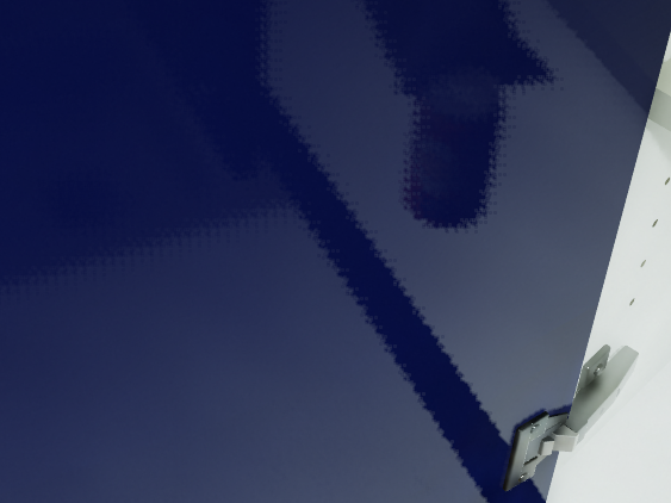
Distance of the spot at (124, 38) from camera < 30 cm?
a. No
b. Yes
a

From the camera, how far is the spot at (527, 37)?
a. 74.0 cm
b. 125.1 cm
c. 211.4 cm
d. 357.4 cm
a

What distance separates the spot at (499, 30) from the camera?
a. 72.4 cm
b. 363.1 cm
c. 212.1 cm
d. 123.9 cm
a

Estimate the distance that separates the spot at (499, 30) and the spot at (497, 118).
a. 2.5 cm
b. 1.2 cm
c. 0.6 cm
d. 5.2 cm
d

